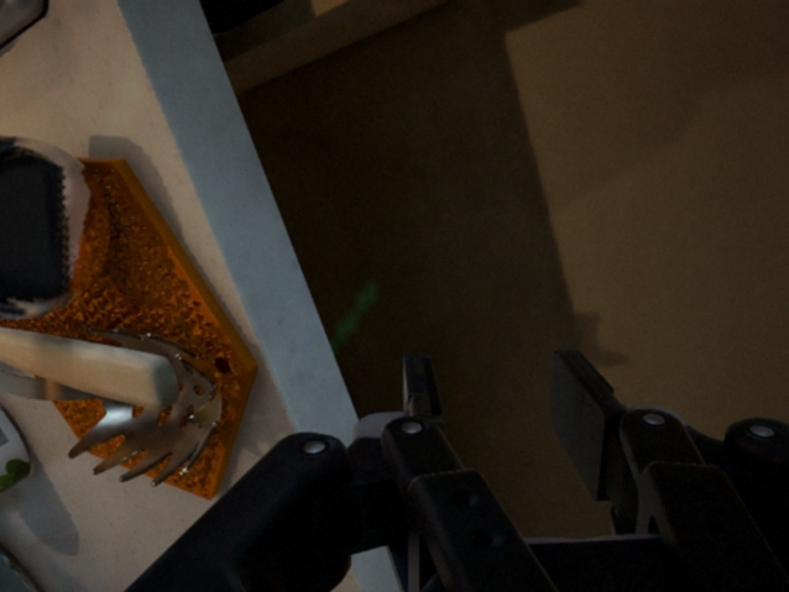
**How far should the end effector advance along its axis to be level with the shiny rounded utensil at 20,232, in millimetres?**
67 millimetres

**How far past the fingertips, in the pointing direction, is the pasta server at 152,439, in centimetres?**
9.0 centimetres

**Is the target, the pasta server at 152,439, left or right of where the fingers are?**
Left

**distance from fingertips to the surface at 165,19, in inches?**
7.1 inches

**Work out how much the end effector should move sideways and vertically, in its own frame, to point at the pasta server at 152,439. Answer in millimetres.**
Left 127 millimetres, down 65 millimetres

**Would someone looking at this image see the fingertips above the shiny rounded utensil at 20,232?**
No

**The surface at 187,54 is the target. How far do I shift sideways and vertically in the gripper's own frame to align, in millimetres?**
Left 101 millimetres, up 92 millimetres

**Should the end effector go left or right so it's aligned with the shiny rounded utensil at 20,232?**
Left

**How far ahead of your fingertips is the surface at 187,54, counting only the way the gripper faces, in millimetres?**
105 millimetres

